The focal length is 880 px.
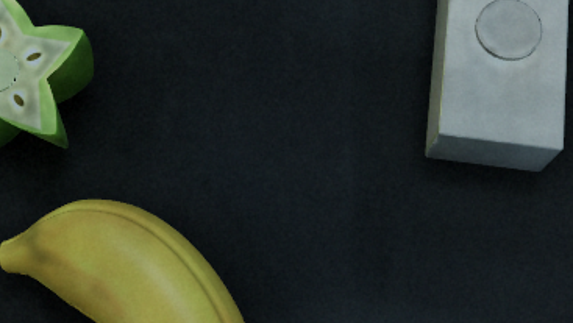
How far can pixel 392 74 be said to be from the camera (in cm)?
28.1

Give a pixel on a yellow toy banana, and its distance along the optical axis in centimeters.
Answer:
[138,255], 22.5 centimeters

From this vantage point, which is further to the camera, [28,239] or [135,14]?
[135,14]

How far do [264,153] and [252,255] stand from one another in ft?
0.105

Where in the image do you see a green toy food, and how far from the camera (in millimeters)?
(3, 55), 243 millimeters

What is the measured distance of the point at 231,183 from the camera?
10.50 inches

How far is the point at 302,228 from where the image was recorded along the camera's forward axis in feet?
0.863

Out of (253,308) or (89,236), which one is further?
(253,308)

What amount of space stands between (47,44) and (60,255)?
0.194ft

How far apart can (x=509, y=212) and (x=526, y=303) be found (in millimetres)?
28

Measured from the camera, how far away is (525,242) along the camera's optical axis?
265 millimetres

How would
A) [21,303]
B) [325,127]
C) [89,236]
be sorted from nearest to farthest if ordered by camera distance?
[89,236], [21,303], [325,127]

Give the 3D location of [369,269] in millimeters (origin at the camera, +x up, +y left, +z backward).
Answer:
(-32, -25, -260)

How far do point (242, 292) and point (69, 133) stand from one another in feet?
0.238

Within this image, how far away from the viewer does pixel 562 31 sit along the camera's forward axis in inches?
10.42

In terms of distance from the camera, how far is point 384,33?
285 millimetres

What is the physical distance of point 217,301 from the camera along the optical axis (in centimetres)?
22.8

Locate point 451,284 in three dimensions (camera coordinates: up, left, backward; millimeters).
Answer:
(-37, -49, -260)

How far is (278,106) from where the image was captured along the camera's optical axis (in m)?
0.276
